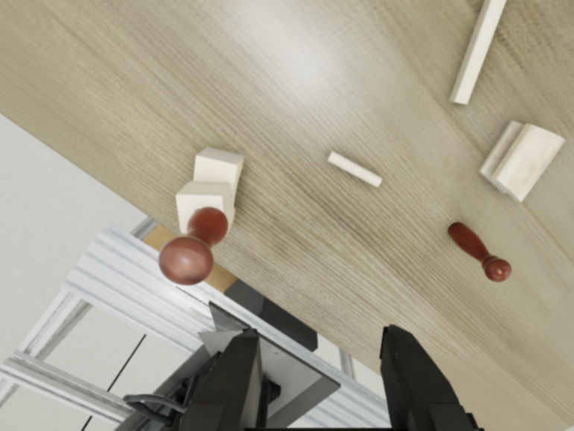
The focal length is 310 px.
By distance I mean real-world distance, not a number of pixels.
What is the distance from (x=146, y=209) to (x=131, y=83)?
0.099 meters

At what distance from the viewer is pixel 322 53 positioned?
217 mm

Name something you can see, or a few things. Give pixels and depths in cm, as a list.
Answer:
- wooden round dowel (333, 156): 23.8 cm
- cube (202, 198): 20.4 cm
- dark red wooden peg (207, 223): 19.0 cm
- wooden square stick (480, 42): 19.9 cm
- dark red wooden pin (477, 247): 22.9 cm
- wooden block (509, 176): 21.7 cm

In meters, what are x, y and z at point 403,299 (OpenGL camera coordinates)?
(0.121, -0.086, -0.303)

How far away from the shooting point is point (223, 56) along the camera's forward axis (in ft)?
0.729

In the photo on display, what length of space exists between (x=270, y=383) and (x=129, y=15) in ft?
1.170

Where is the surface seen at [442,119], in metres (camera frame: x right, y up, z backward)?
(0.123, 0.076, -0.230)

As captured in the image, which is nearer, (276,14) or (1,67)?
(276,14)

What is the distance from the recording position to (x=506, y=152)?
0.752ft

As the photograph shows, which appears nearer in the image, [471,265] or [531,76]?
[531,76]

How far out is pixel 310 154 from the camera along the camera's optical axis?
24.7 cm

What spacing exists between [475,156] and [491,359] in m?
0.249

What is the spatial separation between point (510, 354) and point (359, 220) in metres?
0.255

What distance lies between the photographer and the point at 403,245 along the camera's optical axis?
0.277 metres

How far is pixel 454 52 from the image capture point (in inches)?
8.30

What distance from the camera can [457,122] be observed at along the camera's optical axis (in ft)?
0.756

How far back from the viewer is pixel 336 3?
0.204 metres

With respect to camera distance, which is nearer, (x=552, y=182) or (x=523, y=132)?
(x=523, y=132)
